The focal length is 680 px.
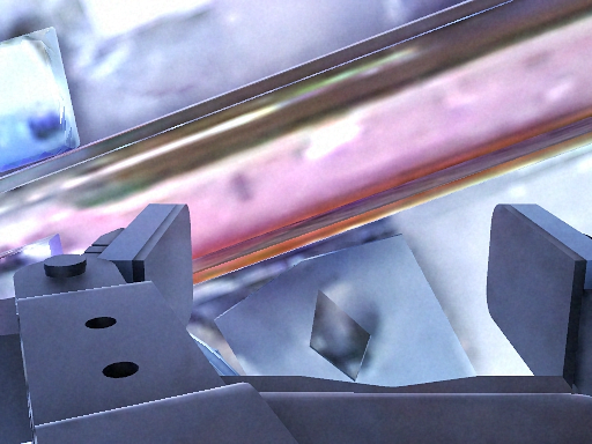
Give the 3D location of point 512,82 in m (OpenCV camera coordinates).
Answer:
(0.075, -0.048, 0.235)

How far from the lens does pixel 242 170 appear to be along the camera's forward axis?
0.242 m

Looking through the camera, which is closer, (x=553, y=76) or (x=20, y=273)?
(x=20, y=273)

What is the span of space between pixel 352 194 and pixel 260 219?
3.4cm

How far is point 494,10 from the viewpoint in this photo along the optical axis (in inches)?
9.00

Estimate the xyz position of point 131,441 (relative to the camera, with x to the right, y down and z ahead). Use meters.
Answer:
(-0.008, 0.011, 0.034)

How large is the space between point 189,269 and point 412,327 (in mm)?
146

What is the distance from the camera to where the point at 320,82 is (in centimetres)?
23.4

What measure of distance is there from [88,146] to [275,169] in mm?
64

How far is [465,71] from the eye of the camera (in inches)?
9.19

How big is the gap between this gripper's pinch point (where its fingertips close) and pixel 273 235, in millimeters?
115

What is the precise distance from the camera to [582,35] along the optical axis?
0.757 ft

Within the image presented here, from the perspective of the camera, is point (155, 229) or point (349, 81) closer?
point (155, 229)

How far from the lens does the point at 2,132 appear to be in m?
0.230

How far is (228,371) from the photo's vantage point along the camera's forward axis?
24.8 centimetres

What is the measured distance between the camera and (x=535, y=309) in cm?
10.5

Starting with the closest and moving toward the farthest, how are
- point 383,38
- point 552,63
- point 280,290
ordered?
point 383,38
point 552,63
point 280,290

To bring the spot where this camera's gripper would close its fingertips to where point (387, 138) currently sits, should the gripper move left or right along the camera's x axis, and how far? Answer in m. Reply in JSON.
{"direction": "right", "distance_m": 0.024}

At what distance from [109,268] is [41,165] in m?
0.153

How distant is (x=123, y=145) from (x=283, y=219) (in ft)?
0.205

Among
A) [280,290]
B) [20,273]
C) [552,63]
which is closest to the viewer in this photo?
[20,273]

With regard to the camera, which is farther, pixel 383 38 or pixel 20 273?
pixel 383 38

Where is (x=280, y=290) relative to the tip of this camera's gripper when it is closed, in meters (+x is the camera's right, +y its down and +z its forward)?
(-0.014, 0.019, 0.128)

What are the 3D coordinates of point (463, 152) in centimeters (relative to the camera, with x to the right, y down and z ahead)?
(5.9, -2.5, 24.0)

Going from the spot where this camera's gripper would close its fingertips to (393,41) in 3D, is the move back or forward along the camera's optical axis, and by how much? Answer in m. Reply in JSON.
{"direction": "forward", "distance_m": 0.086}

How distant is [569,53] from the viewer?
232 millimetres

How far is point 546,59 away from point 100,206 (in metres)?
0.165
